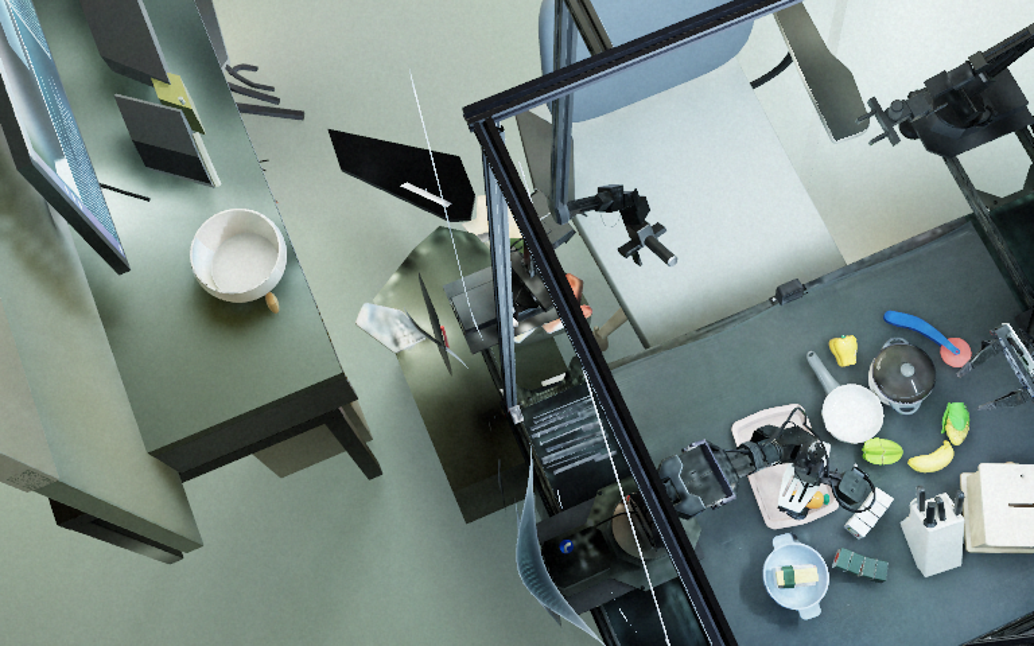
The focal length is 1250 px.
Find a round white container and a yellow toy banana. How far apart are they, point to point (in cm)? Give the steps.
Round white container: pixel (226, 248), depth ≈ 230.2 cm
Yellow toy banana: pixel (926, 464), depth ≈ 235.4 cm
Offset in the image plane ≈ 137.3 cm
Depth offset = 235.4 - 230.2 = 5.2 cm
Straight-line distance = sqrt(offset in the image plane^2 + depth offset^2) = sqrt(137.3^2 + 5.2^2) = 137.4 cm
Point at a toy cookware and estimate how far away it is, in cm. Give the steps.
Position in the image: (910, 365)
Edge pixels: (872, 373), (935, 373)
Size in the image = 935 - 872 = 63 px
Real size ≈ 11.9 cm
Distance from the camera = focal length * real size / size in the image = 1250 * 11.9 / 63 = 236.1 cm
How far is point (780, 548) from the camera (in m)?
2.308
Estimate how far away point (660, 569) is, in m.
2.294
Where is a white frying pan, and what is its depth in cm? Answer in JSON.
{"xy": [863, 411], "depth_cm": 241.5}
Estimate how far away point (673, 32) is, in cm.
122.1
